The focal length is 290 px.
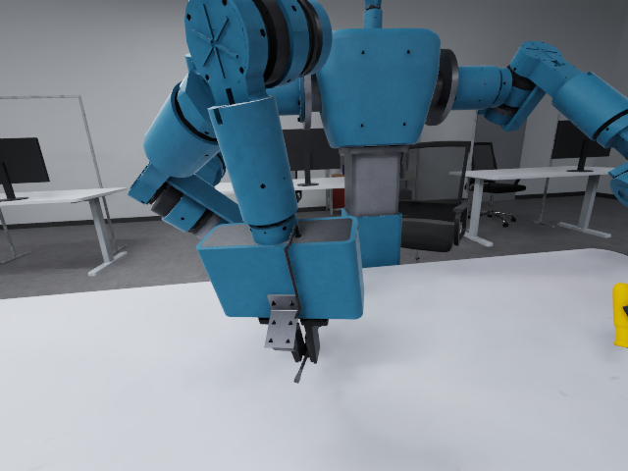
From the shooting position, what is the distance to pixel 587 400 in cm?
33.4

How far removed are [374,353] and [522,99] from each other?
74.7 centimetres

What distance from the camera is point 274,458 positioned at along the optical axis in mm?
285

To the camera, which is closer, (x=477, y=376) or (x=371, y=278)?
(x=477, y=376)

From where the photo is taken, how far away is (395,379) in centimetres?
37.7

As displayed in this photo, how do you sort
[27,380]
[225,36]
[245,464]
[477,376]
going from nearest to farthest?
[225,36], [245,464], [477,376], [27,380]

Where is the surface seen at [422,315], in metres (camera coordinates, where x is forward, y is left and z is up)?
(0.517, -0.194, -0.143)

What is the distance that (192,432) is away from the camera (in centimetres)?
31.5

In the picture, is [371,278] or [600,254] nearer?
[371,278]

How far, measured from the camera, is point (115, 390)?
37.7 centimetres

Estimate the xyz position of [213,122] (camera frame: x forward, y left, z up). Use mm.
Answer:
(197, 69, 77)

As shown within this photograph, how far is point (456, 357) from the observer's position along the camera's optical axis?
0.411 metres

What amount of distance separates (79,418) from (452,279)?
67.6 centimetres

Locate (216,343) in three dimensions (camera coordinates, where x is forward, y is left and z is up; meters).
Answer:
(0.461, 0.156, -0.173)

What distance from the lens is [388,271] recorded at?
709 mm

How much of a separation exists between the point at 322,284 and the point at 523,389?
0.308 meters

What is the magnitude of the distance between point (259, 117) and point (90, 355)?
0.478 m

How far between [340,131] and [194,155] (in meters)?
0.444

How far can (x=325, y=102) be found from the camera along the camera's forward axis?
2.199 feet

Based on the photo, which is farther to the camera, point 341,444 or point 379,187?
point 379,187

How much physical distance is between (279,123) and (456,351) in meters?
0.404

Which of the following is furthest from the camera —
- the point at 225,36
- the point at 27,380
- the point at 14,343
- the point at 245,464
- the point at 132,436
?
the point at 14,343

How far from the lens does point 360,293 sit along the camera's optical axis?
0.254 m
